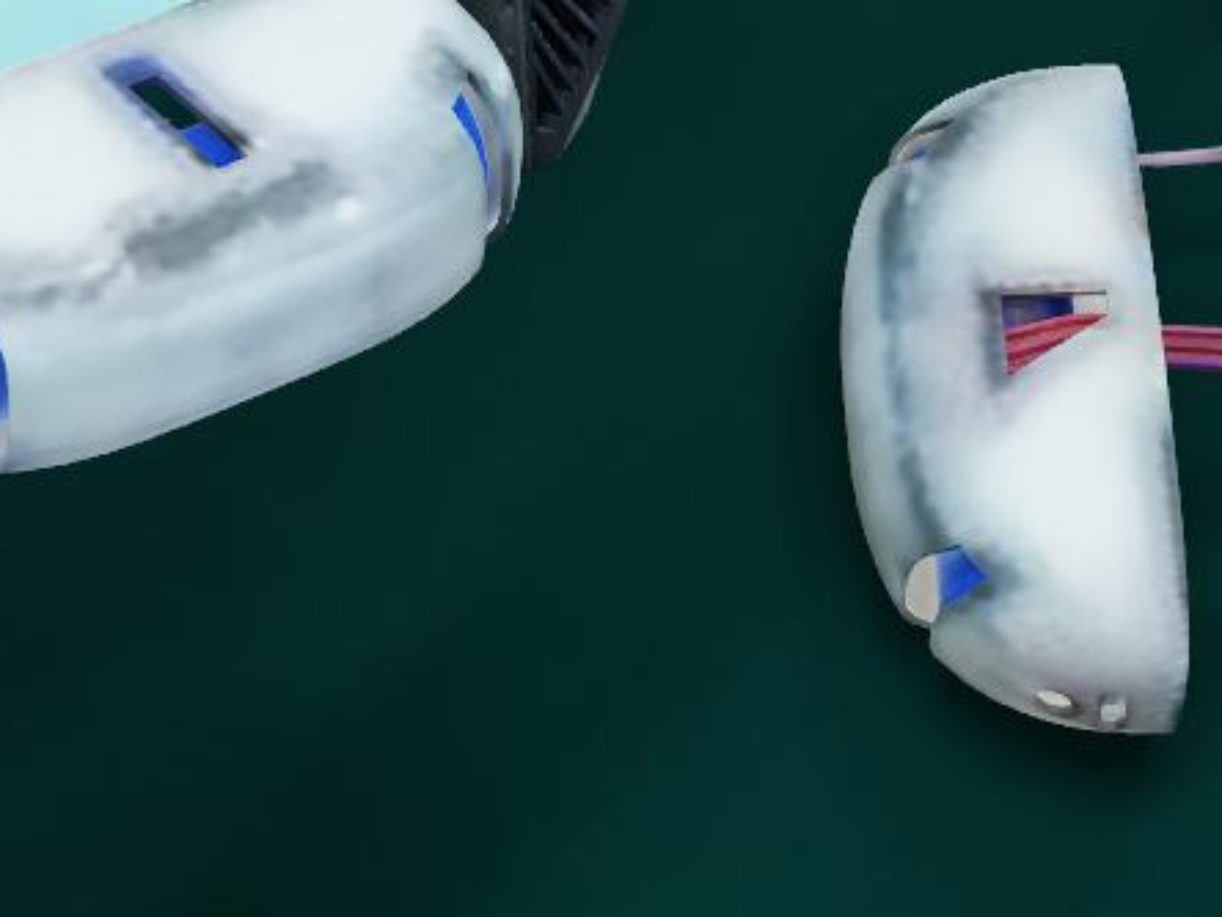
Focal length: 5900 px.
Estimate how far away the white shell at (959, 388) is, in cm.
77.3
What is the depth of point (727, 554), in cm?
76.3
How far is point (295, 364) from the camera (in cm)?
59.9
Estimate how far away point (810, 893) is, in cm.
73.9
